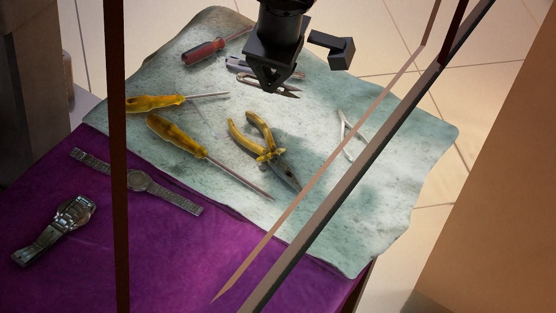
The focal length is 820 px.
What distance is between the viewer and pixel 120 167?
0.236m

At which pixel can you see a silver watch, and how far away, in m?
[142, 178], 1.098 m

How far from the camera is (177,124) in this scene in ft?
3.853

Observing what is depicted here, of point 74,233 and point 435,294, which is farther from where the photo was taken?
point 435,294

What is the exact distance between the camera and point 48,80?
1.462m

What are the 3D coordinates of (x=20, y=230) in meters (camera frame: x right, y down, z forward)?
(-0.324, 0.093, 1.035)

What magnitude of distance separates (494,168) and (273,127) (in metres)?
0.560

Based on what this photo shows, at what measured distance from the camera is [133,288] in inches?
39.50

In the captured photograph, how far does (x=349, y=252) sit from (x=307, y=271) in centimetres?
6.5

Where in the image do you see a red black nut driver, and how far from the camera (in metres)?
[214,44], 1.260 metres

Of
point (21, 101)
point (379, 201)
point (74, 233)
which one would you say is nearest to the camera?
point (74, 233)

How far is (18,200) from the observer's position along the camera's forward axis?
106.2 cm

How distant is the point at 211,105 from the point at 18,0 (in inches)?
13.48

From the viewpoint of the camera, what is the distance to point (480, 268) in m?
1.760

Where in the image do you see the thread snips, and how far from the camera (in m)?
[243, 75], 1.166 m

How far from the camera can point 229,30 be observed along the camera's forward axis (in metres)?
1.309

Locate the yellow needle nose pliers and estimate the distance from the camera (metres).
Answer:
[267, 155], 1.139 metres

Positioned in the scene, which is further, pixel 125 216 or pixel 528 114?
pixel 528 114

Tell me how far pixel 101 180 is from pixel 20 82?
1.274 feet

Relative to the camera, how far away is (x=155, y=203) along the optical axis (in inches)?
42.74

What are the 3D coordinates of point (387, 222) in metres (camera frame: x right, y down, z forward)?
(0.149, 0.089, 1.109)

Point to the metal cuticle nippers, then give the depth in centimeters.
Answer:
(341, 137), 118.8 centimeters

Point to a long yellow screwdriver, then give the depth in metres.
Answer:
(154, 124), 1.138 metres
